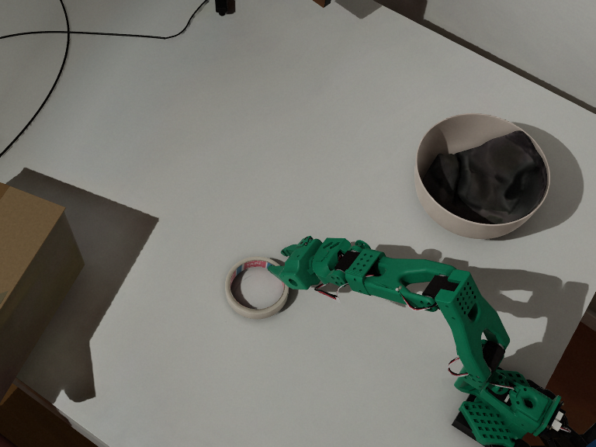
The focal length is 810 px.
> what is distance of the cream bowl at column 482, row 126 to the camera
126cm
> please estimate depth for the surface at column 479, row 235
117cm
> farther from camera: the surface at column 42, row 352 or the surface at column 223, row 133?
the surface at column 223, row 133
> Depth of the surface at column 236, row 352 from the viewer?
112cm
